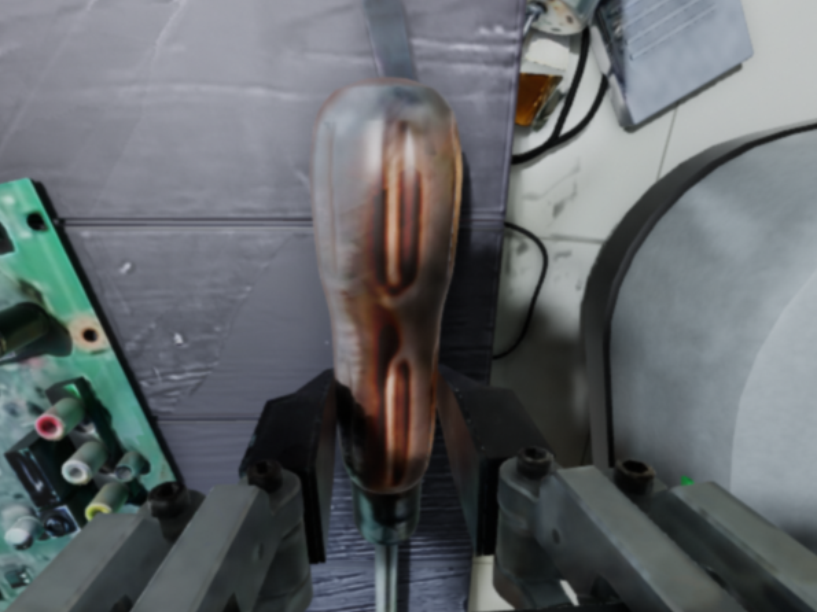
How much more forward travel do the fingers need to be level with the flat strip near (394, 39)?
approx. 0.013 m
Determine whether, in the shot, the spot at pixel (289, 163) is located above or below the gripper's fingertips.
above
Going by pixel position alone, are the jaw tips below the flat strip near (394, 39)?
yes
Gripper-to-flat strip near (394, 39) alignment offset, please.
right: 0.003 m and up: 0.083 m
